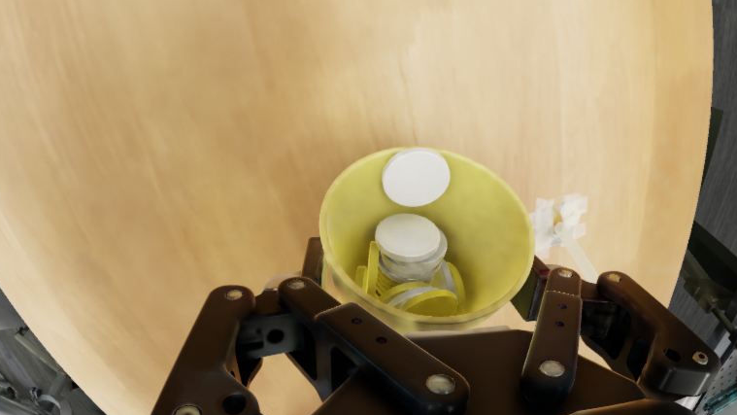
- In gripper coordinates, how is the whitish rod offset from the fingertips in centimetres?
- 10.8 cm right, 1.9 cm down and 2.0 cm forward from the fingertips.
